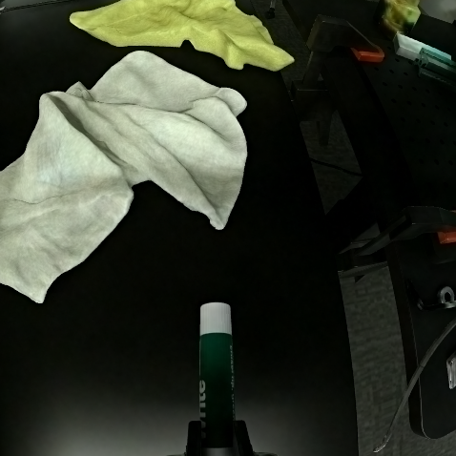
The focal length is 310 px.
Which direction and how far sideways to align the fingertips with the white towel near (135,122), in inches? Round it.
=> My estimate is 3in left.
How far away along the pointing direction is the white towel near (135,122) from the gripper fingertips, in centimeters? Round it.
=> Close to 17cm.
